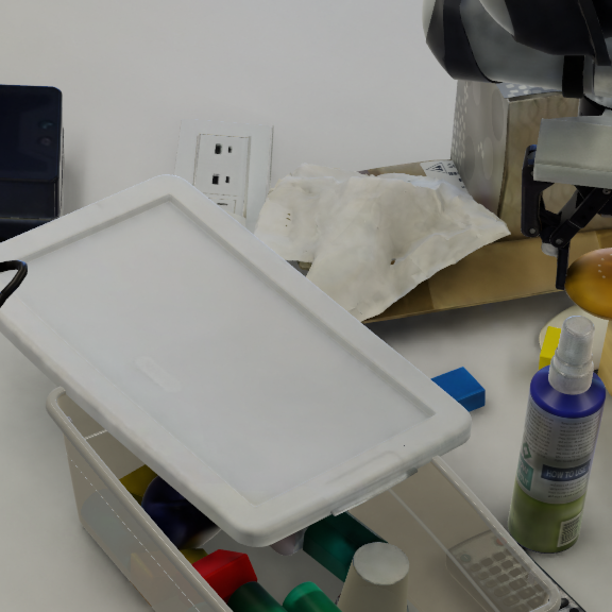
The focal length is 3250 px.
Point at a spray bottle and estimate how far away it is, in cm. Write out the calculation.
Location: (549, 496)
Edges: (519, 454), (591, 466)
Span in the image = √((591 - 519)² + (466 - 454)²) = 73 px
Actual span ≈ 4.9 cm
Depth = focal length × actual span / span in the image = 3250 × 4.9 / 73 = 218.2 cm
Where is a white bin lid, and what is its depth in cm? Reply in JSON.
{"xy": [190, 285], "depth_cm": 226.8}
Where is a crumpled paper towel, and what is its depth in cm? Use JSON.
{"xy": [340, 236], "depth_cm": 239.7}
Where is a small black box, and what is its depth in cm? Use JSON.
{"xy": [3, 154], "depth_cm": 244.0}
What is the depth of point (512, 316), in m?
2.439
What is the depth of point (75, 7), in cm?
269.9
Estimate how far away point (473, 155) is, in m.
2.444
